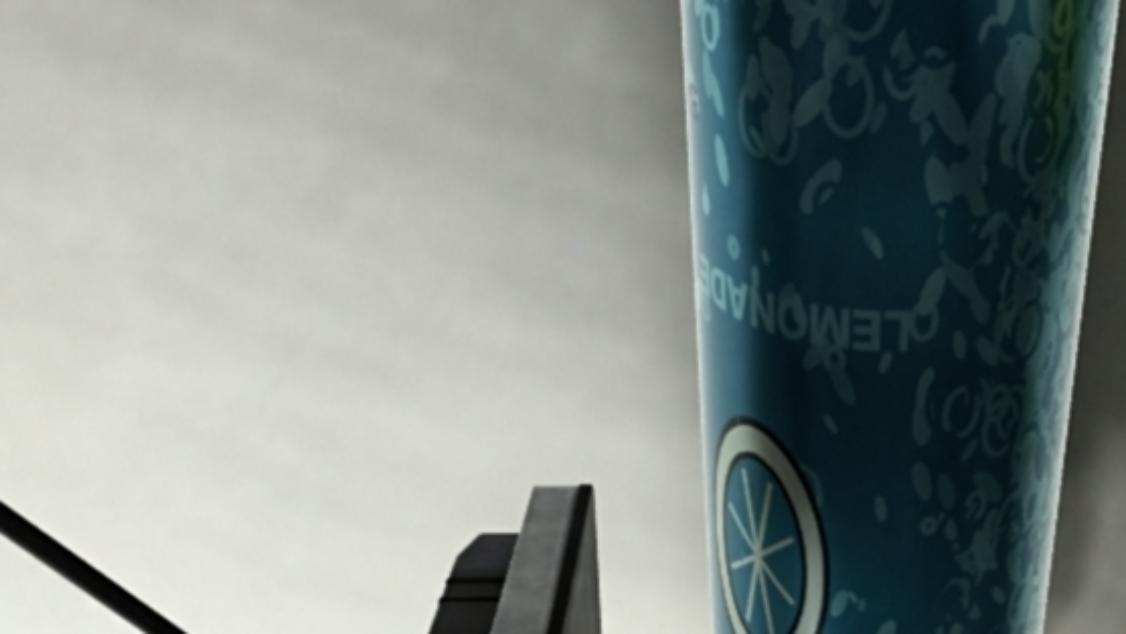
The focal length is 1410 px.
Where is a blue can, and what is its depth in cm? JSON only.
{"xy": [932, 175], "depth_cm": 19.5}
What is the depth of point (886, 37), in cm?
18.5
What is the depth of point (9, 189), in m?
0.266
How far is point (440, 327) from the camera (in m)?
0.281
